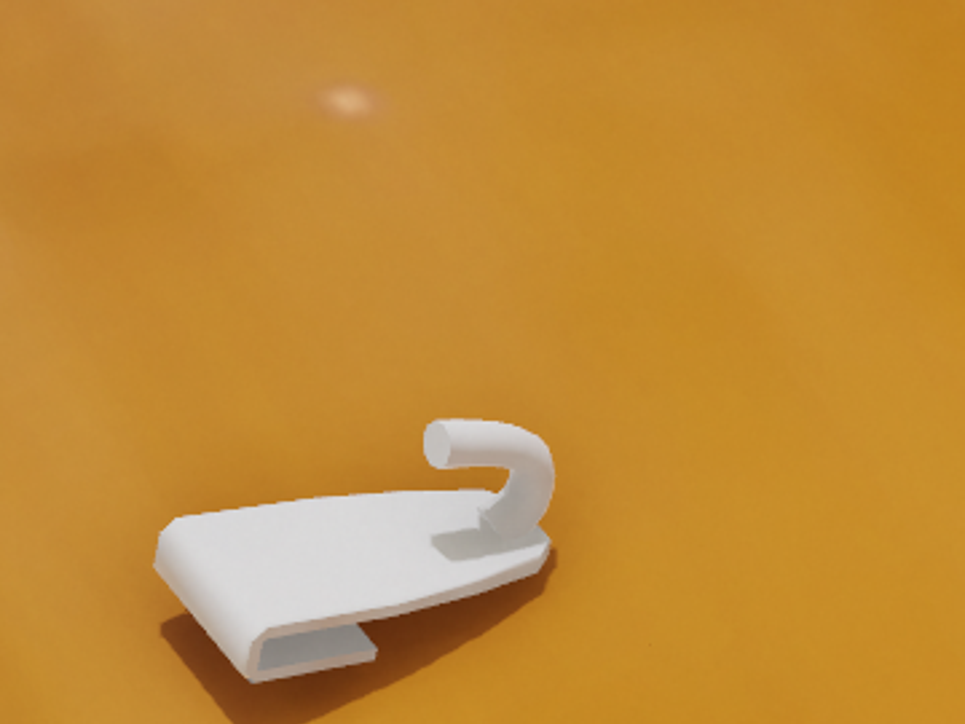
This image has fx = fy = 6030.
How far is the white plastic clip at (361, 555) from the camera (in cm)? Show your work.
Actual span: about 3.7 cm
Opposite edges: (196, 618), (554, 483)
Span in the image = sqrt((554 - 196)^2 + (618 - 483)^2) = 383 px
Distance from the camera = focal length * actual span / span in the image = 6030 * 3.7 / 383 = 58.3 cm
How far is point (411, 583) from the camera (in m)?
0.55
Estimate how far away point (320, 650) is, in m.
0.54
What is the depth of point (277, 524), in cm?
54.9
